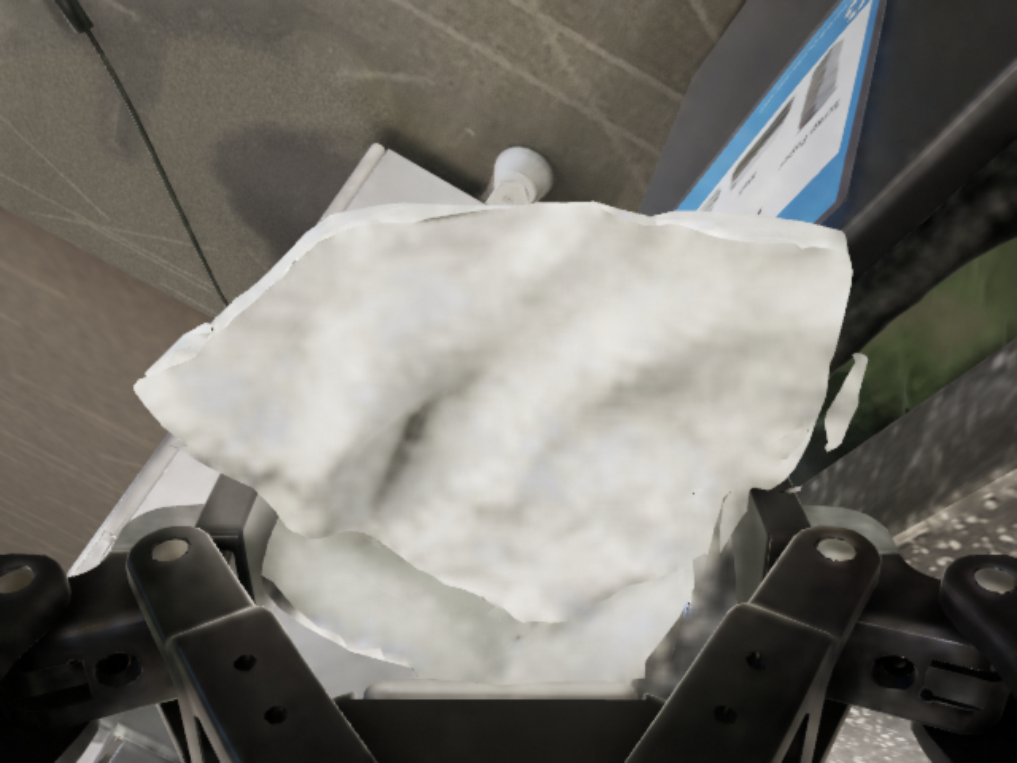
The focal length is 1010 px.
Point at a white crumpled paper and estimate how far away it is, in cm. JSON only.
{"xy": [572, 507], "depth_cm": 14.2}
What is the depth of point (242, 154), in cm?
144.7
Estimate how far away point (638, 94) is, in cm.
116.3
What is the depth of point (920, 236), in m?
0.401
